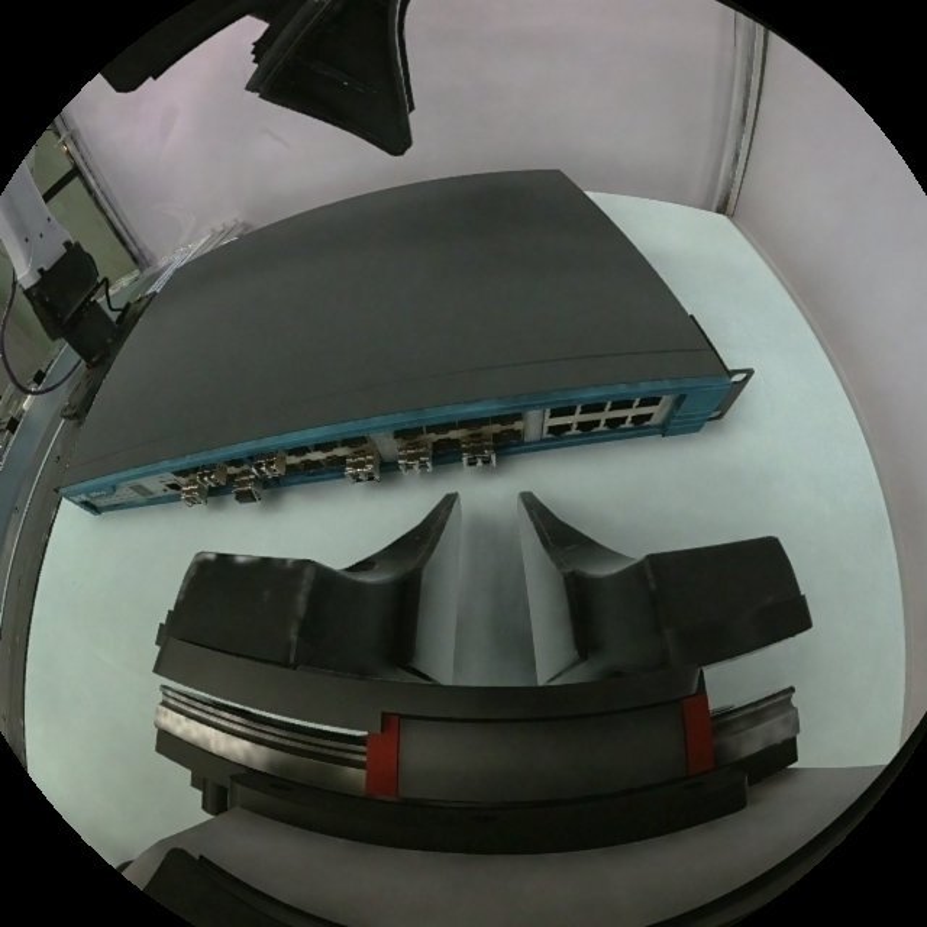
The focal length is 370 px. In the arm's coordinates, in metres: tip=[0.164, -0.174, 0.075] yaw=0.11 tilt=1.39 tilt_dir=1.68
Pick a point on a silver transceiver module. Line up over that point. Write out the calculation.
Silver transceiver module: pixel (478, 448)
Where the gripper would land: (491, 514)
Error right in the picture ≈ -0.004 m
Error up in the picture ≈ 0.023 m
Picture right, in the arm's axes = (cos(yaw), sin(yaw)) = (cos(0.11), sin(0.11)) = (0.994, 0.110)
Picture up, in the arm's axes = (-sin(yaw), cos(yaw)) = (-0.110, 0.994)
Move = error right × picture right + error up × picture up = -0.004 × (0.994, 0.110) + 0.023 × (-0.110, 0.994) = (-0.007, 0.022) m
New position = tip + move = (0.164, -0.174) + (-0.007, 0.022) = (0.157, -0.152) m
Length of the move = √((-0.007)² + 0.022²) = 0.023 m
Lined up before the move (within 0.02 m)? 0.023 ≥ 0.02, so no
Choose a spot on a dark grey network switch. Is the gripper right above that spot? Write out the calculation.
Dark grey network switch: pixel (407, 332)
Where the gripper would land: (491, 514)
Error right in the picture ≈ -0.034 m
Error up in the picture ≈ 0.076 m
Picture right, in the arm's axes = (cos(yaw), sin(yaw)) = (cos(0.11), sin(0.11)) = (0.994, 0.110)
Picture up, in the arm's axes = (-sin(yaw), cos(yaw)) = (-0.110, 0.994)
Move = error right × picture right + error up × picture up = -0.034 × (0.994, 0.110) + 0.076 × (-0.110, 0.994) = (-0.042, 0.072) m
New position = tip + move = (0.164, -0.174) + (-0.042, 0.072) = (0.122, -0.102) m
Length of the move = √((-0.042)² + 0.072²) = 0.083 m
Lined up (within 0.02 m)? 0.083 ≥ 0.02, so no
